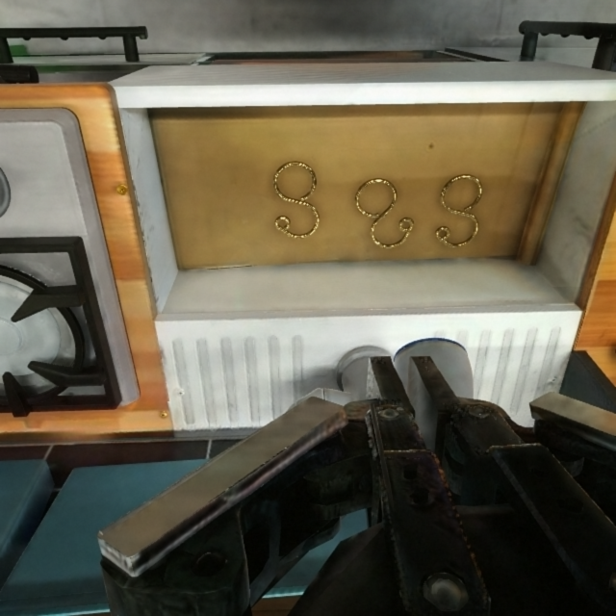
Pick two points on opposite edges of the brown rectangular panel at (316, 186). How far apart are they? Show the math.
Actual size ≈ 32.9 cm
Endpoints: (162, 188), (560, 183)
Size in pixels = √((560 - 162)² + (188 - 183)²) = 398 px
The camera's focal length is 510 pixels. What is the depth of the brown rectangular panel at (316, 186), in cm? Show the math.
Distance from the camera = focal length × actual size / size in pixels = 510 × 32.9 / 398 = 42.2 cm
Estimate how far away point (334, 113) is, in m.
0.39
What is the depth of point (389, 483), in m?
0.09
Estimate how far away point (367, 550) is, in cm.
8.5
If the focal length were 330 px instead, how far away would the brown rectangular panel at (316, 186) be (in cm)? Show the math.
Distance from the camera = focal length × actual size / size in pixels = 330 × 32.9 / 398 = 27.3 cm
